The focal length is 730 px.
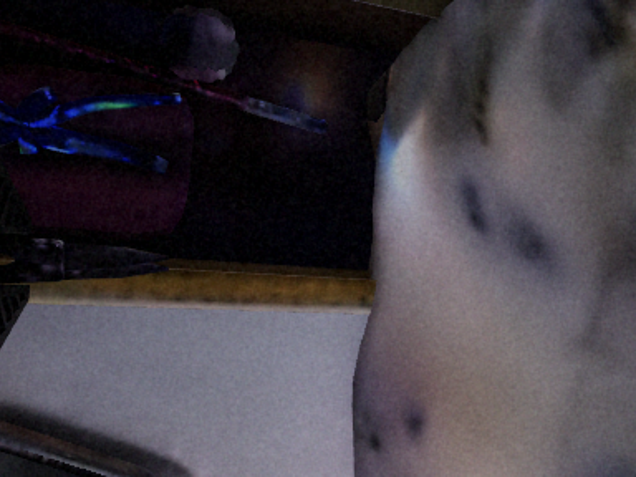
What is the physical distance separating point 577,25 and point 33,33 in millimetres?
253

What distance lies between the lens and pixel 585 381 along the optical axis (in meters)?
0.290

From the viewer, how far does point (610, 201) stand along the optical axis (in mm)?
304

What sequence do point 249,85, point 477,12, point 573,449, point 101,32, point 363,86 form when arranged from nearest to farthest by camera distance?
point 573,449 → point 477,12 → point 101,32 → point 249,85 → point 363,86

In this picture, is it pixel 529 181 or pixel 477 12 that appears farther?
pixel 477 12

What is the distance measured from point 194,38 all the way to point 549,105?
0.174 meters

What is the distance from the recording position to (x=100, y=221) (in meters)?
0.350

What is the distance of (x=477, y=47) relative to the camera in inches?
12.85

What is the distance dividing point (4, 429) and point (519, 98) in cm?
23.9

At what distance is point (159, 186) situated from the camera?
35.8 cm

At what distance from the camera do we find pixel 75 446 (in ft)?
0.860

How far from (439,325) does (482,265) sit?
0.030 metres

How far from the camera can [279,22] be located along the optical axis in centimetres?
41.3

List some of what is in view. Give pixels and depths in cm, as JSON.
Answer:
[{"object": "shiny blue accessory", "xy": [30, 130], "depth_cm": 32.3}, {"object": "dark snips", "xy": [80, 257], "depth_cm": 20.2}]

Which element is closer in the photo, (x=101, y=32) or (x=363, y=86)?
(x=101, y=32)

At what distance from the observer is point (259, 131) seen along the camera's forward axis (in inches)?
16.22

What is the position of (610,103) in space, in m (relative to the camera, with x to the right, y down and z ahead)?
(0.122, -0.056, 0.305)

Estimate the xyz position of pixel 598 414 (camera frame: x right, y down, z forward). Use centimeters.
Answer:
(11.0, 6.9, 28.7)
